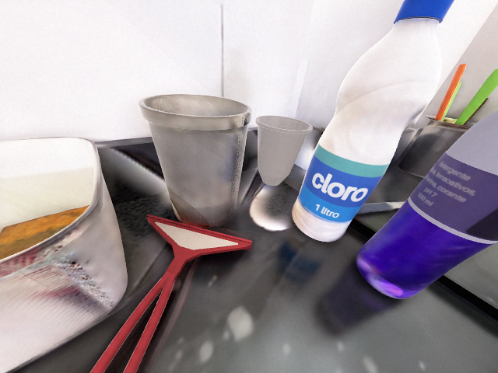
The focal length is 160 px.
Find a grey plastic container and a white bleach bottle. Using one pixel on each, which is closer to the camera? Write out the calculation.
Grey plastic container: at (276, 147), depth ≈ 26.4 cm
White bleach bottle: at (388, 80), depth ≈ 12.3 cm
Comparison: 12.3 < 26.4
Closer to the camera: white bleach bottle
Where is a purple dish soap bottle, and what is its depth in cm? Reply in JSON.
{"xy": [469, 176], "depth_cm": 10.8}
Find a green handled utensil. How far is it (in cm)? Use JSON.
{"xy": [492, 79], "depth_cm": 28.3}
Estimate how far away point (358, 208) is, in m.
0.194
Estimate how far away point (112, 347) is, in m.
0.118
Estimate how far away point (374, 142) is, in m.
0.148
